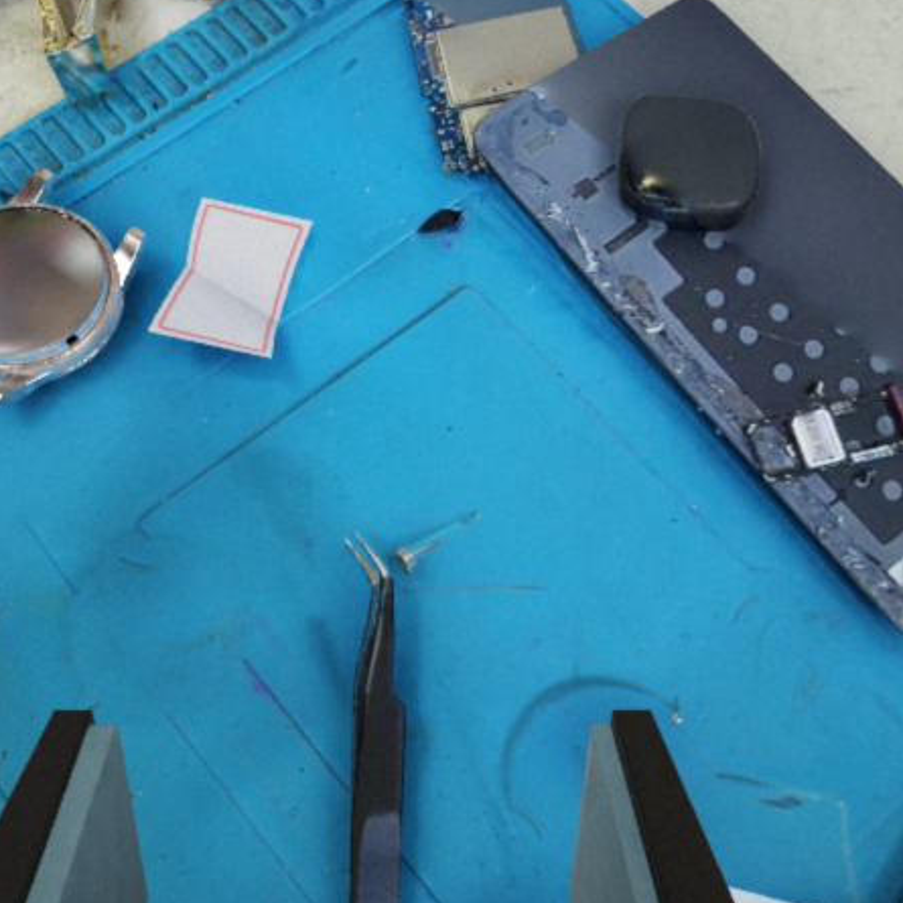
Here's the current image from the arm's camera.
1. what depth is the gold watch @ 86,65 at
25.8 cm.
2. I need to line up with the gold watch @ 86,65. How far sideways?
6.9 cm to the left.
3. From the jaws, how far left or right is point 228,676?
2.9 cm to the left.
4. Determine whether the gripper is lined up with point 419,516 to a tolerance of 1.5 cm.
No.
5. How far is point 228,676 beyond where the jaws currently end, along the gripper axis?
8.7 cm.
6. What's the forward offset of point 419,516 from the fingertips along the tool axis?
11.4 cm.
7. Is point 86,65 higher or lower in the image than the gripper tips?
Higher.
